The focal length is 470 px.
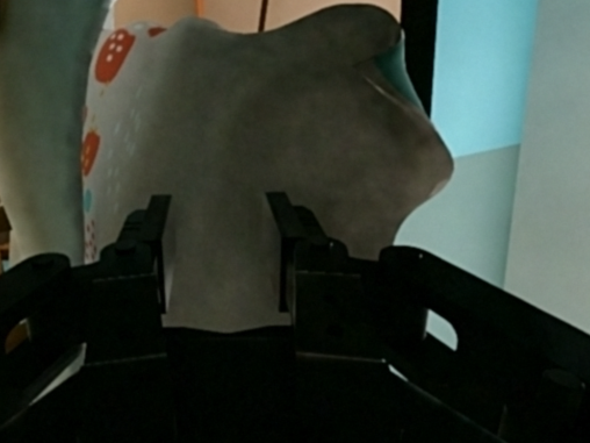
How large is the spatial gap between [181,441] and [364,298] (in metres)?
0.04

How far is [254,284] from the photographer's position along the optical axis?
0.18 meters

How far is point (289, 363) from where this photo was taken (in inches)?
3.07

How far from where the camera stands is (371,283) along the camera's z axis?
11.1 cm

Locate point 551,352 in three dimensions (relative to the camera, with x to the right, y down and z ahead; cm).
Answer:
(3.8, 2.0, 8.6)

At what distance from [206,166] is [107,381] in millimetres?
136

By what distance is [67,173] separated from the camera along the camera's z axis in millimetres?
241

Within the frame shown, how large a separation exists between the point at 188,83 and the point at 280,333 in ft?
0.45

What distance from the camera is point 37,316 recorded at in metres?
0.10

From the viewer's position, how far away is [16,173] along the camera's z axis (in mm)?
272

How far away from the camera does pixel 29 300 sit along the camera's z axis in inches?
3.42

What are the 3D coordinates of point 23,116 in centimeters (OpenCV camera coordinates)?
(-16.3, -6.3, 24.9)

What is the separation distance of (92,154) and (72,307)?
0.21 m

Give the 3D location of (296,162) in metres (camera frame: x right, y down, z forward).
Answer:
(-0.002, -0.023, 0.178)

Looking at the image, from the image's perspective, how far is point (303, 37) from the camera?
0.17 metres

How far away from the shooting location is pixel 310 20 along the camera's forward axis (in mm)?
167
